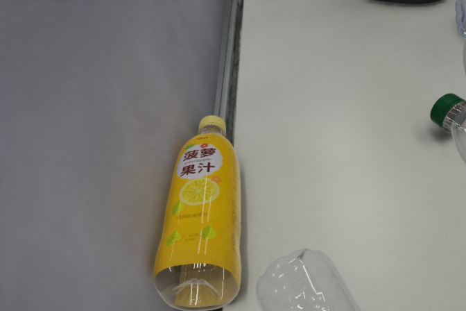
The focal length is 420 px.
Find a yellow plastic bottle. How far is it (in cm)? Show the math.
Pixel: (197, 200)
Opposite edges: (164, 216), (240, 216)
Size in the image = 240 - 164 = 76 px
Real size ≈ 6.5 cm
Depth = focal length × real size / size in the image = 420 × 6.5 / 76 = 35.9 cm
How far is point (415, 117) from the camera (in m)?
0.438
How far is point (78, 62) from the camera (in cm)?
28.0
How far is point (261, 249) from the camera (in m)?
0.381
